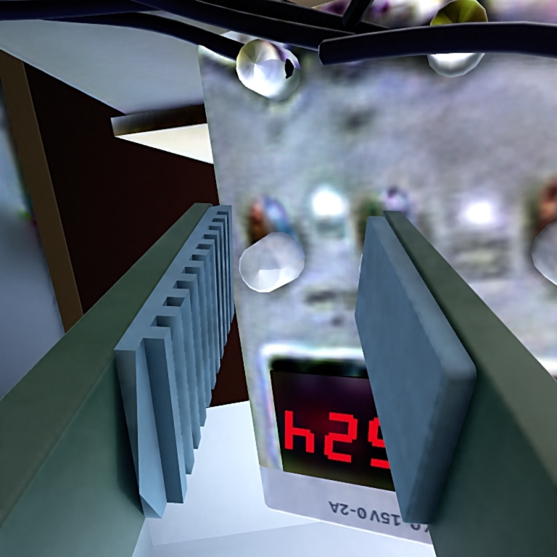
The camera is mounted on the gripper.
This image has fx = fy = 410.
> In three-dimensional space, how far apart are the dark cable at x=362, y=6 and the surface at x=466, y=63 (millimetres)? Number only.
23
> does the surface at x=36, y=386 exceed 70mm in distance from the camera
no
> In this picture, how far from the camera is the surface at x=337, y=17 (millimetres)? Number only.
86
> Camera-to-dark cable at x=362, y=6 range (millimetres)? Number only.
79
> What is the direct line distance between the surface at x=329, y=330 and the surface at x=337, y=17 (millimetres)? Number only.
76
